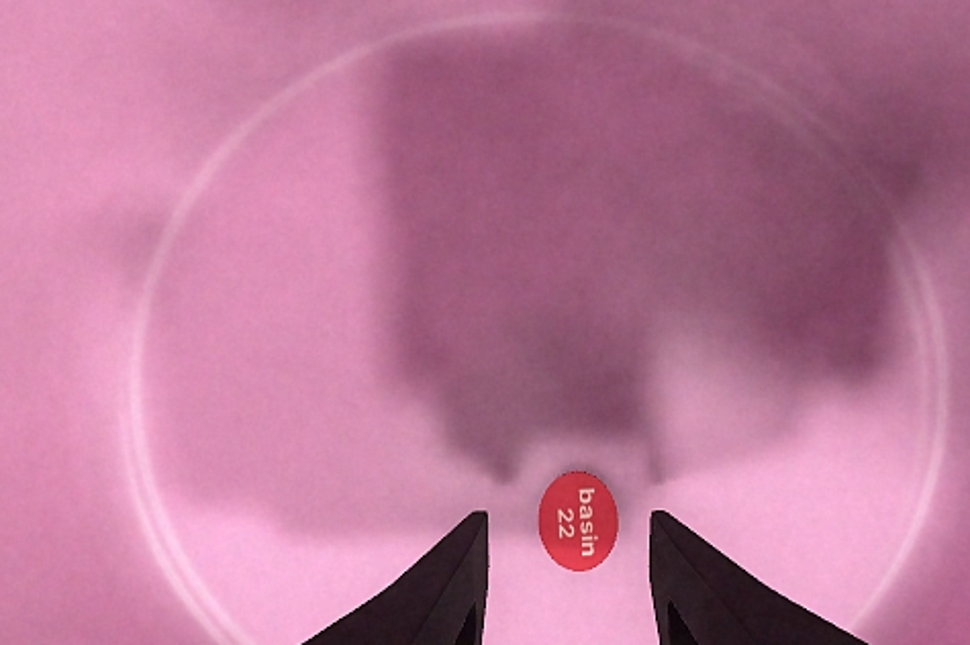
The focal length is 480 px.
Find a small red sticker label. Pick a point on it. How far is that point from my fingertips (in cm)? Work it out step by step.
Where the fingertips would meet: pixel (569, 540), depth: about 9.1 cm
Small red sticker label: pixel (587, 525), depth: about 10.7 cm
Ahead = object depth - fingertip depth = 10.7 - 9.1 = 1.6 cm
Right of the fingertips: about 0.5 cm
Down from the fingertips: about 0.5 cm
Straight-line distance = sqrt(ahead^2 + right^2 + down^2) = sqrt(1.6^2 + 0.5^2 + 0.5^2) = 1.7 cm
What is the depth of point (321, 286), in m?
0.10
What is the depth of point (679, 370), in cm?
10.2
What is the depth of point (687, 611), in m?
0.07
